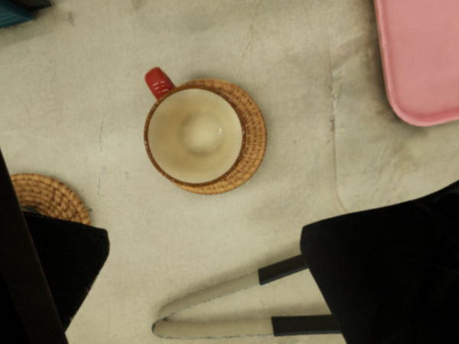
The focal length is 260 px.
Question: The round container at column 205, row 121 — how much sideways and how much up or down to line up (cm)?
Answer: 0.7cm to the left, then 1.6cm up

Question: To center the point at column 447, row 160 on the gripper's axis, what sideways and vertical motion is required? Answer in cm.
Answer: 20.4cm to the right, then 1.8cm down

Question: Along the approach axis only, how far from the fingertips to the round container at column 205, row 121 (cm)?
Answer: ~11.0cm

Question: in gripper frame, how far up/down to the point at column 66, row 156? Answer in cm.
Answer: 1.8cm down

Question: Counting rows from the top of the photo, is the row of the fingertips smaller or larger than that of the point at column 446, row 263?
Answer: smaller

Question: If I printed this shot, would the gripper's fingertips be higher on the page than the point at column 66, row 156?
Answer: no

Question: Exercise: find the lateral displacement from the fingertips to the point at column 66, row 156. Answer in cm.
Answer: 13.4cm to the left

